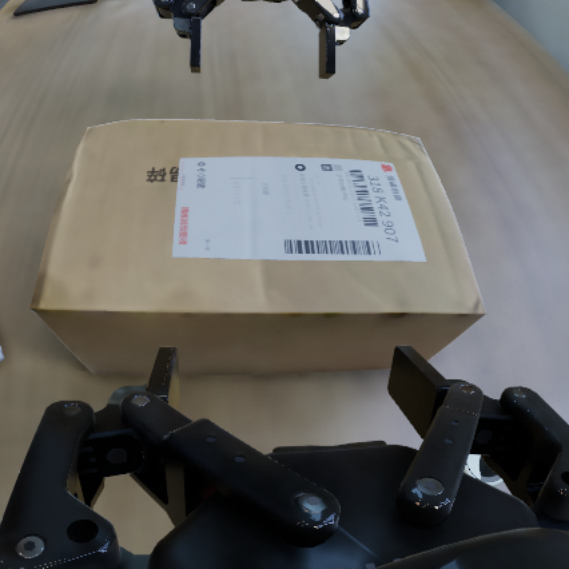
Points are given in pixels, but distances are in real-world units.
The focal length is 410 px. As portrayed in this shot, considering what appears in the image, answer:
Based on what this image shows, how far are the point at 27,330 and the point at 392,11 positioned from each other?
796 millimetres

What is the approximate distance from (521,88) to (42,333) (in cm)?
77.6

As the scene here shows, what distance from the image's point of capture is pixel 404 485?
0.241 feet

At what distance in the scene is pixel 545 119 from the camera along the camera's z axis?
54.9cm

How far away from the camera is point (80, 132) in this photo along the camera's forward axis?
371 millimetres

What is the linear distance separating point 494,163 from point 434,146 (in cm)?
8.4

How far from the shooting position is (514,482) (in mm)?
106

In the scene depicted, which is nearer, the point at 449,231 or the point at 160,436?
the point at 160,436

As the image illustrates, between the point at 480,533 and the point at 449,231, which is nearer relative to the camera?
the point at 480,533

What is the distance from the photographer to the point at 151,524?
0.213 meters

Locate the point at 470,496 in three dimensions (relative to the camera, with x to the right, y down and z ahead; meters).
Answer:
(0.043, 0.046, 0.078)

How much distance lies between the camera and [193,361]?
0.791ft

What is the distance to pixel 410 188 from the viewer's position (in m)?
0.243

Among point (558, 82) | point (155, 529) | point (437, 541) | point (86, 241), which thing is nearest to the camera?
point (437, 541)

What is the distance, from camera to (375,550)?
0.064 metres

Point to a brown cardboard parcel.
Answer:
(281,279)

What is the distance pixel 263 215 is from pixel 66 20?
1.962 ft

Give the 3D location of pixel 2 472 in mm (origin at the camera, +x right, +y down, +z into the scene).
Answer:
(-183, 125, 207)
